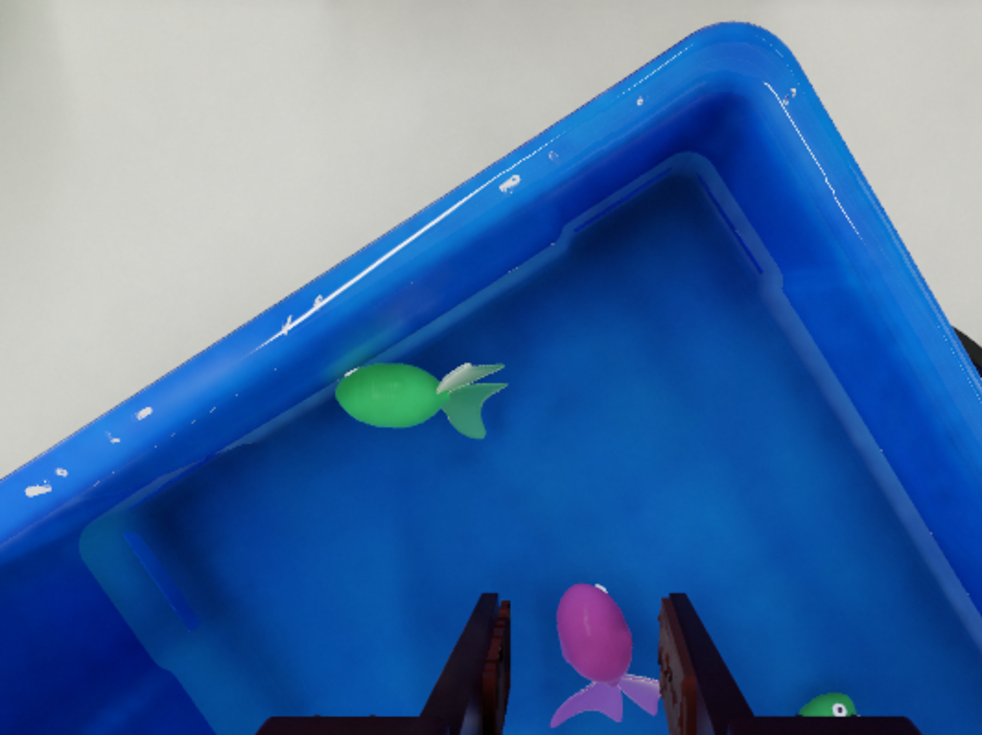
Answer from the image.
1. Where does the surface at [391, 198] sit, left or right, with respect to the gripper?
left
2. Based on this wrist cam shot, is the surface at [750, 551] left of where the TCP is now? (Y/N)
N
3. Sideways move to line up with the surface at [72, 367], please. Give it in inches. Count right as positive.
-5.5
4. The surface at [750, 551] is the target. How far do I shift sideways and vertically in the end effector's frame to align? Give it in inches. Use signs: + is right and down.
1.8, -0.4
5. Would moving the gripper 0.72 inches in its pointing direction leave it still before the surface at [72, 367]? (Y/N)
Y
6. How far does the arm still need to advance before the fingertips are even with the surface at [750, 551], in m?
0.036
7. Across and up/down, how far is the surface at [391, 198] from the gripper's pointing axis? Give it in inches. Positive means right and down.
-2.0, -4.2
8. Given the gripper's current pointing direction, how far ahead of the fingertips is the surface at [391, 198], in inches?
1.5
